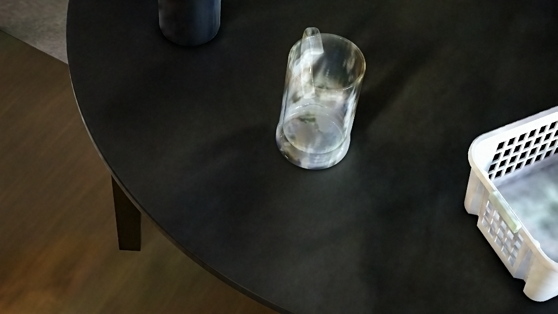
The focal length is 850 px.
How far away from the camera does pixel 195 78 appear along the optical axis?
1166 millimetres

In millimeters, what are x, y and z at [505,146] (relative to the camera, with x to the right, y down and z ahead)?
(274, -12, 1030)

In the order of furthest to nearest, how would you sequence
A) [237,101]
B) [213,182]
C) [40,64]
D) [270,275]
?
1. [40,64]
2. [237,101]
3. [213,182]
4. [270,275]

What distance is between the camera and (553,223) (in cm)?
107.3

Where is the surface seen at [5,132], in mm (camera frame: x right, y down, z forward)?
(-645, -57, 2016)

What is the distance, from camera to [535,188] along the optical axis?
43.38 inches

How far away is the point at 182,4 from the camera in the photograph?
44.39 inches

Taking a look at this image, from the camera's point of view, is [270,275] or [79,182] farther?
[79,182]

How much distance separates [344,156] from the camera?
1110 millimetres

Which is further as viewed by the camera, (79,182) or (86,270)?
(79,182)

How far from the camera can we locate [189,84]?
115.9 centimetres

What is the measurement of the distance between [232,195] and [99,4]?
377 millimetres

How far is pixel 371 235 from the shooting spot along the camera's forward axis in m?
1.045

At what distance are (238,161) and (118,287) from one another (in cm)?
81.8

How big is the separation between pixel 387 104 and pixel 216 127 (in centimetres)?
23.6

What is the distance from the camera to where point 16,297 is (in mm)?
1777

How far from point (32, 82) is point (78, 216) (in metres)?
0.410
